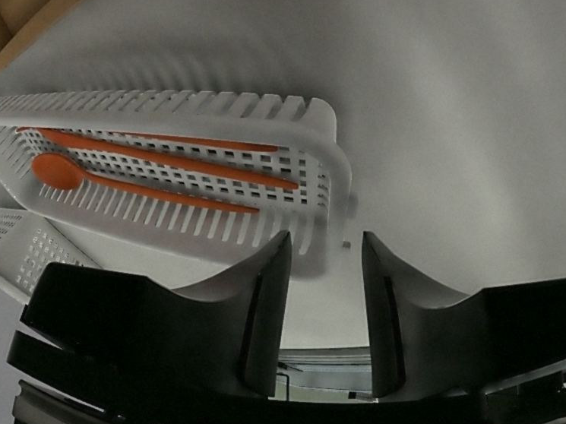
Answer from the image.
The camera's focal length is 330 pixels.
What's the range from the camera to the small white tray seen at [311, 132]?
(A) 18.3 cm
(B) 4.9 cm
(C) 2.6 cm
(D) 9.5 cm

D

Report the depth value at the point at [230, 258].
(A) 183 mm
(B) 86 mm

A

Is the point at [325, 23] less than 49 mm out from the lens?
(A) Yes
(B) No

B

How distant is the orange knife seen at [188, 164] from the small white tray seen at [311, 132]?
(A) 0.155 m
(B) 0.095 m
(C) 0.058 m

B

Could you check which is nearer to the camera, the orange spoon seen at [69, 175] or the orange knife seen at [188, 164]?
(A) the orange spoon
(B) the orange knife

B

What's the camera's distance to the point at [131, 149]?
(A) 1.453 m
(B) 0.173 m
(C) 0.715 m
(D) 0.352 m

B

